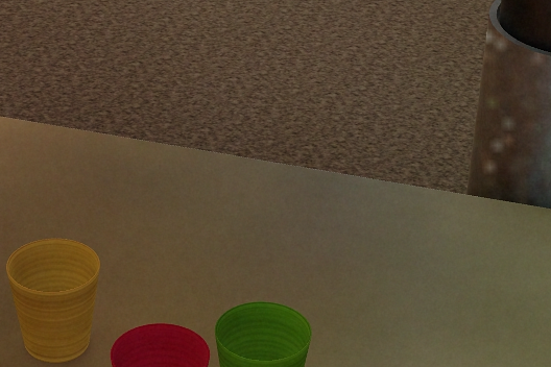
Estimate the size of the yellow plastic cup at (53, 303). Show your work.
Physical size ≈ 10.3 cm
Opposite edges: (53, 239), (53, 362)
Size in the image = 362 - 239 = 123 px
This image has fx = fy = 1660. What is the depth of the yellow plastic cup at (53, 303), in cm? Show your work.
Depth = focal length * physical size / size in the image = 1660 * 10.3 / 123 = 139.0 cm
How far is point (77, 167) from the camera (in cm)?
162.7
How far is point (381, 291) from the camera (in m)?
1.483
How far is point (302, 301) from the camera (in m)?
1.465
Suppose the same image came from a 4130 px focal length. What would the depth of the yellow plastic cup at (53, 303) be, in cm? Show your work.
Depth = focal length * physical size / size in the image = 4130 * 10.3 / 123 = 345.8 cm
